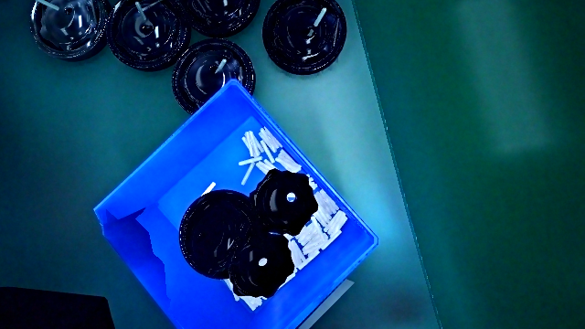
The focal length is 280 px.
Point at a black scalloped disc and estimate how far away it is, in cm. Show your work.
Pixel: (273, 184)
Edges: (248, 196), (317, 207)
Span in pixels = sqrt((317 - 248)**2 + (207 - 196)**2) = 70 px
Actual span ~ 4.9 cm
Depth = focal length * actual span / span in pixels = 280 * 4.9 / 70 = 19.6 cm
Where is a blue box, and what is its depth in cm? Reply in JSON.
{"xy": [218, 135], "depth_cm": 19.8}
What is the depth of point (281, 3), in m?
0.206
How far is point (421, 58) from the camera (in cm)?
23.7
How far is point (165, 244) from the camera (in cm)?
20.0
